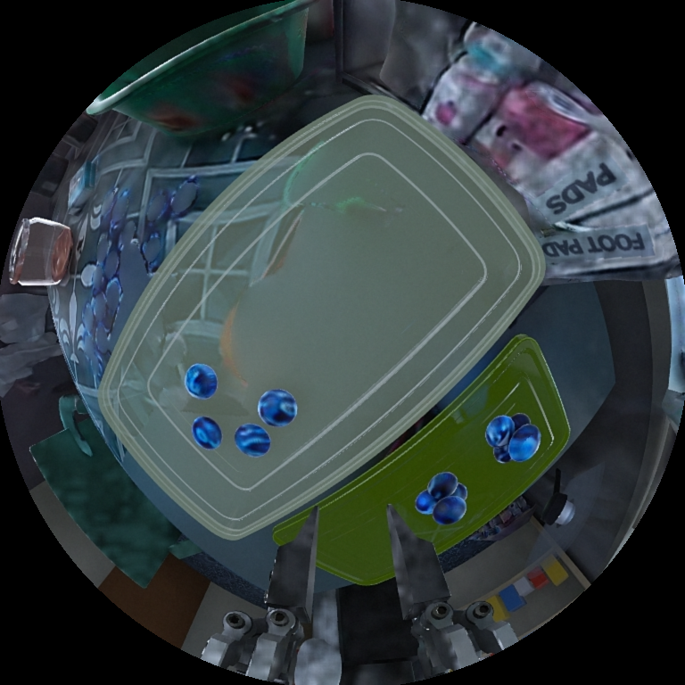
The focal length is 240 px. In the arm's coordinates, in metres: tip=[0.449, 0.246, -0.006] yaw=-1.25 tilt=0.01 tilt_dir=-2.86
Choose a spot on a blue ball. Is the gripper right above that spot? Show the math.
Blue ball: at (278, 408)
Where the gripper would land: (349, 439)
Offset right in the image ≈ -0.047 m
Offset up in the image ≈ 0.034 m
Image right, in the arm's axes = (cos(yaw), sin(yaw)) = (cos(-1.25), sin(-1.25)) = (0.315, -0.949)
Image up, in the arm's axes = (-sin(yaw), cos(yaw)) = (0.949, 0.315)
Move = offset right * image right + offset up * image up = -0.047 * (0.315, -0.949) + 0.034 * (0.949, 0.315) = (0.017, 0.055) m
New position = tip + move = (0.449, 0.246) + (0.017, 0.055) = (0.466, 0.301) m
Distance to move = sqrt(0.017^2 + 0.055^2) = 0.058 m
Lined up (within 0.02 m)? 0.058 >= 0.02, so no
